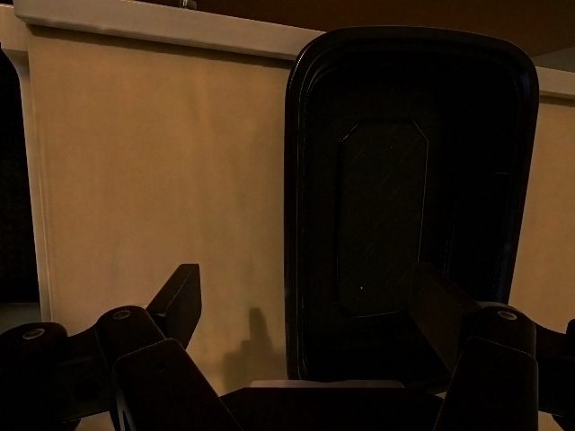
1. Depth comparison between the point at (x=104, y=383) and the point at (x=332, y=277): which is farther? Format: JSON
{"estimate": "point at (x=332, y=277)"}
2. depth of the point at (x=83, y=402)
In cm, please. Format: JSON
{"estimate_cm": 7.4}
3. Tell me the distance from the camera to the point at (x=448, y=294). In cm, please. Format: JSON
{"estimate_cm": 9.5}
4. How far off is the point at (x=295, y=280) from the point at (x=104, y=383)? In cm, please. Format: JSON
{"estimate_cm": 11.0}
